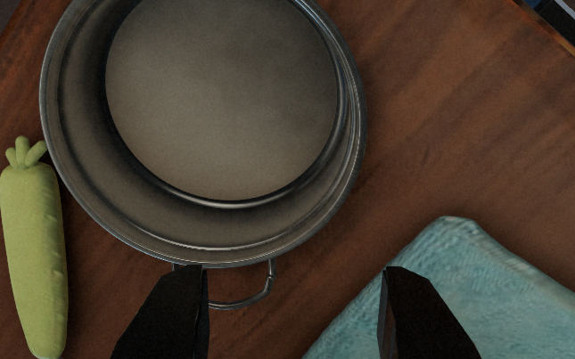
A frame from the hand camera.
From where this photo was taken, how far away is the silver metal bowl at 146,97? about 236 millimetres
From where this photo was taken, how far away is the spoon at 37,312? about 263 millimetres
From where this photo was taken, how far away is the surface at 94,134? about 234 millimetres
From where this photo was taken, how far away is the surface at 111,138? about 242 millimetres
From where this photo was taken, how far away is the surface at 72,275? about 272 millimetres
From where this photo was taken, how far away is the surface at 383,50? about 222 millimetres
